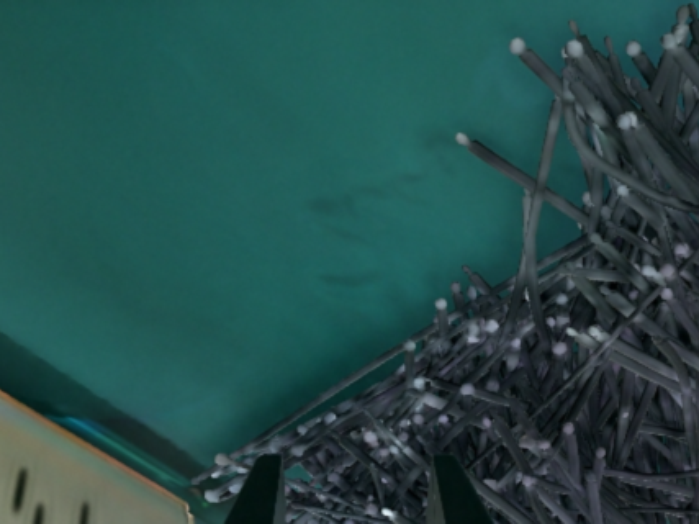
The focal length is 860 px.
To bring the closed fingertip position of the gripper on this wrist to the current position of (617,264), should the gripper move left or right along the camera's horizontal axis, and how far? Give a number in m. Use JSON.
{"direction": "right", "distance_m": 0.044}

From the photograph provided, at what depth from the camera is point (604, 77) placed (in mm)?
130

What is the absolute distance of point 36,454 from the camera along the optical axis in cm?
16.8

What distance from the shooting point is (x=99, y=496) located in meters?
0.177

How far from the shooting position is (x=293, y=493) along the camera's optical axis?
187 mm

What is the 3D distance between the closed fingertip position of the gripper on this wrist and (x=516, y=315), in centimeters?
5.5

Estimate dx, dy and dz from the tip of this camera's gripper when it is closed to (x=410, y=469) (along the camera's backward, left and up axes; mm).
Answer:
(-55, -11, -11)

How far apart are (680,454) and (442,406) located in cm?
6.0

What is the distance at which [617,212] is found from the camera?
0.144 meters

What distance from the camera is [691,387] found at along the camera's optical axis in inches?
6.46

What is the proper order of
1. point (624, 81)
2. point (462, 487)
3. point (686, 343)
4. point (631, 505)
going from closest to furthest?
point (462, 487)
point (624, 81)
point (686, 343)
point (631, 505)

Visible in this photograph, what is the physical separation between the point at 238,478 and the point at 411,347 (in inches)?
2.47

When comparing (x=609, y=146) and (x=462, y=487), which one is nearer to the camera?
(x=462, y=487)

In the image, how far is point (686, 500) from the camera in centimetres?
19.8

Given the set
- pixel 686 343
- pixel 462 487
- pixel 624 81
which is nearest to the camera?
pixel 462 487

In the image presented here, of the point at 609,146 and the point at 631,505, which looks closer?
the point at 609,146

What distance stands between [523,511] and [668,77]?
3.42 inches

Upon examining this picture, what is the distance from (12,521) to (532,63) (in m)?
0.121

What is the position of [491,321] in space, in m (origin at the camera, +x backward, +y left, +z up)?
(-0.161, -0.027, -0.011)

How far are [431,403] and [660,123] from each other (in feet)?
0.225

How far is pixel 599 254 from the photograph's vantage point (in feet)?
0.491

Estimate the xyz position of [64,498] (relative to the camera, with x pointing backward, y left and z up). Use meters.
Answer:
(-0.169, 0.056, -0.047)

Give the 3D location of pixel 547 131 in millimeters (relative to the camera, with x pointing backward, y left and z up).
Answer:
(-139, -32, 21)

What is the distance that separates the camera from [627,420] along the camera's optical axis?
17.0cm

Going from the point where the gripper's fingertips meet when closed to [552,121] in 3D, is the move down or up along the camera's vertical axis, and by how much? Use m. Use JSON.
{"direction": "up", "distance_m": 0.053}

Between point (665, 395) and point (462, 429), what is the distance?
1.67 inches

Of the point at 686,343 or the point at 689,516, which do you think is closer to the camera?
the point at 686,343
